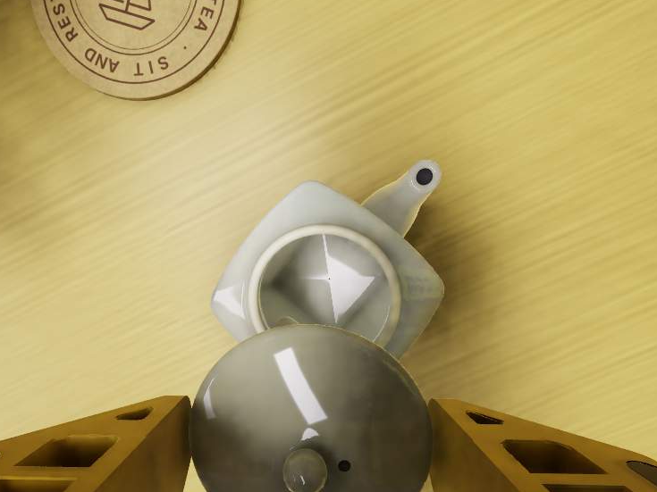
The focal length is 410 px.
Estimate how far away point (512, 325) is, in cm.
19.3
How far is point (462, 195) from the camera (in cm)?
18.8
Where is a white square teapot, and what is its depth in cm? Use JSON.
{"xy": [390, 277], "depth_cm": 12.4}
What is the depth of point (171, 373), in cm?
20.7
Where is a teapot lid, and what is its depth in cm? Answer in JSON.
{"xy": [315, 468], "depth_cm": 7.6}
